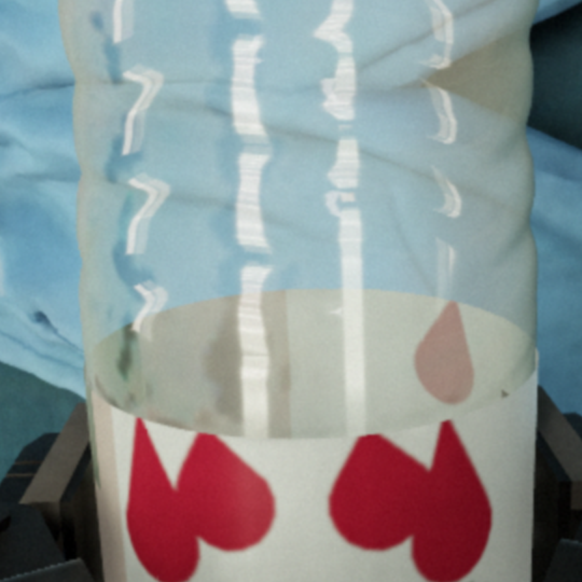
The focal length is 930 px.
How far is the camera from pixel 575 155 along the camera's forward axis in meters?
0.269

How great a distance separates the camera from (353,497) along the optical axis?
0.107 meters

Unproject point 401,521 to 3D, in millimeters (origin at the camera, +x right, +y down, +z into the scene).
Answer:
(13, 27, 109)

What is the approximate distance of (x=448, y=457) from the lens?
10.9 centimetres

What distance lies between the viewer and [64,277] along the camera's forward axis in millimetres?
403

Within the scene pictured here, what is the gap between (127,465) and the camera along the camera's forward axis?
0.116 m

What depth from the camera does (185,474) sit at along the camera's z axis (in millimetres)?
110

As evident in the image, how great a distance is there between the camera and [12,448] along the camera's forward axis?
0.503 meters

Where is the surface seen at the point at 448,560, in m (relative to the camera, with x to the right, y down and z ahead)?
(0.019, 0.033, 0.113)

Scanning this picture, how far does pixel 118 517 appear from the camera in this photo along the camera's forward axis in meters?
0.121

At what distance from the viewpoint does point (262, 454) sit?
10.6 cm

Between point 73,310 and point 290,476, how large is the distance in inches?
12.03

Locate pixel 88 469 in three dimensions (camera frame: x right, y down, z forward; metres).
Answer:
(-0.028, 0.024, 0.127)
